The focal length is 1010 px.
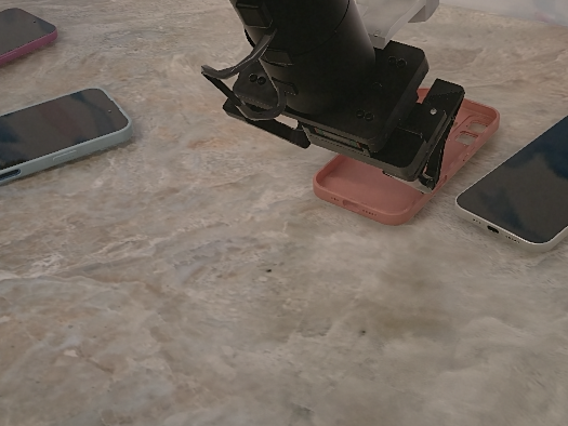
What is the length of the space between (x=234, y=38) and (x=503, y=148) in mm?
269

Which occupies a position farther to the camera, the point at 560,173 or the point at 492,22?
the point at 492,22

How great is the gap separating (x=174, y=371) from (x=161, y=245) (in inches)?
4.37

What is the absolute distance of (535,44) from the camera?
2.748 ft

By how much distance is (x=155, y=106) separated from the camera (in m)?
0.780

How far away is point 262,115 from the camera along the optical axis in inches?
21.41

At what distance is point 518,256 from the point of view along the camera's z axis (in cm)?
62.1

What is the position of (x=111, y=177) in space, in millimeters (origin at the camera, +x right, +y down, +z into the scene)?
(-120, -25, 705)

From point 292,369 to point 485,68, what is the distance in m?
0.361

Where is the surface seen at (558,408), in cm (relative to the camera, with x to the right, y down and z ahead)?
(14.3, 10.2, 52.4)

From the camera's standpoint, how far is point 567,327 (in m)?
0.571

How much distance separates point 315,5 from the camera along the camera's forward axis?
1.639 feet

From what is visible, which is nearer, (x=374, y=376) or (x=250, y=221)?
(x=374, y=376)

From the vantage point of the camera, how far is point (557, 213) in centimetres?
63.9

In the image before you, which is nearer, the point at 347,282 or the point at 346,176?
the point at 347,282

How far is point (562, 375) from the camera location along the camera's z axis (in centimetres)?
54.1

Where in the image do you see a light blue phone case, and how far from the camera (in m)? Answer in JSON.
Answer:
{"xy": [43, 160], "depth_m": 0.707}

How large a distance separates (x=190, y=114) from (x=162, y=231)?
0.144 metres
